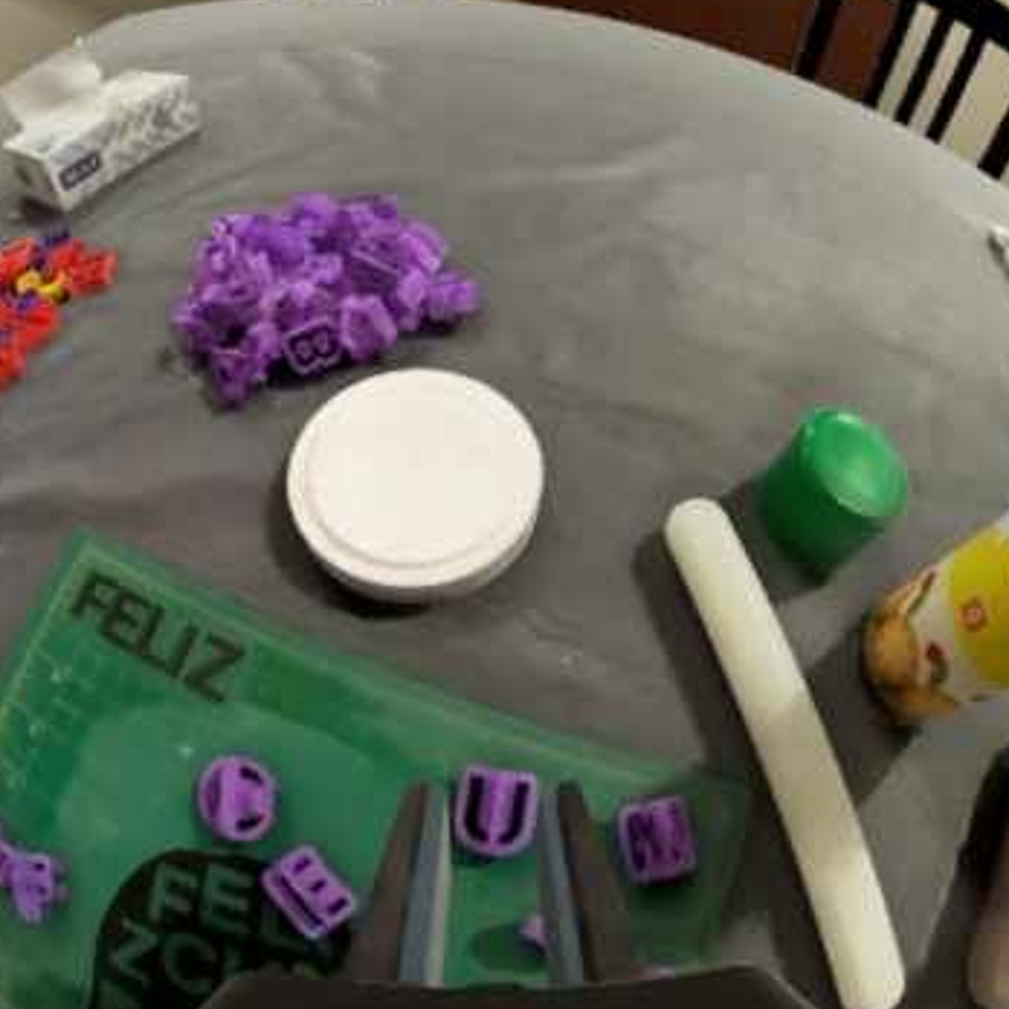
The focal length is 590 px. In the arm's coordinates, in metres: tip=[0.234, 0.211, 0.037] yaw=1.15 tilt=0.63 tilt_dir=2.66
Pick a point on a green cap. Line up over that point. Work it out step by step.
Green cap: at (865, 488)
Spot straight below the gripper: (479, 819)
Error right in the picture ~ 0.152 m
Error up in the picture ~ 0.109 m
Picture right, in the arm's axes = (cos(yaw), sin(yaw)) = (cos(1.15), sin(1.15)) = (0.408, 0.913)
Picture up, in the arm's axes = (-sin(yaw), cos(yaw)) = (-0.913, 0.408)
Move = error right * picture right + error up * picture up = 0.152 * (0.408, 0.913) + 0.109 * (-0.913, 0.408) = (-0.038, 0.183) m
Target = tip + move = (0.234, 0.211) + (-0.038, 0.183) = (0.196, 0.394) m
Distance to move = sqrt((-0.038)**2 + 0.183**2) = 0.187 m
Lined up to begin with (within 0.02 m)? 0.187 >= 0.02, so no
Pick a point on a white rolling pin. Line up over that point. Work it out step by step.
White rolling pin: at (833, 897)
Spot straight below the gripper: (479, 819)
Error right in the picture ~ 0.121 m
Error up in the picture ~ -0.041 m
Picture right, in the arm's axes = (cos(yaw), sin(yaw)) = (cos(1.15), sin(1.15)) = (0.408, 0.913)
Picture up, in the arm's axes = (-sin(yaw), cos(yaw)) = (-0.913, 0.408)
Move = error right * picture right + error up * picture up = 0.121 * (0.408, 0.913) + (-0.041) * (-0.913, 0.408) = (0.087, 0.094) m
Target = tip + move = (0.234, 0.211) + (0.087, 0.094) = (0.321, 0.305) m
Distance to move = sqrt(0.087**2 + 0.094**2) = 0.128 m
Lined up to begin with (within 0.02 m)? 0.128 >= 0.02, so no
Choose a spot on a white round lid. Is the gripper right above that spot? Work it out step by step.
White round lid: at (465, 482)
Spot straight below the gripper: (479, 819)
Error right in the picture ~ -0.006 m
Error up in the picture ~ 0.120 m
Picture right, in the arm's axes = (cos(yaw), sin(yaw)) = (cos(1.15), sin(1.15)) = (0.408, 0.913)
Picture up, in the arm's axes = (-sin(yaw), cos(yaw)) = (-0.913, 0.408)
Move = error right * picture right + error up * picture up = -0.006 * (0.408, 0.913) + 0.120 * (-0.913, 0.408) = (-0.112, 0.043) m
Target = tip + move = (0.234, 0.211) + (-0.112, 0.043) = (0.122, 0.254) m
Distance to move = sqrt((-0.112)**2 + 0.043**2) = 0.120 m
Lined up (within 0.02 m)? 0.120 >= 0.02, so no
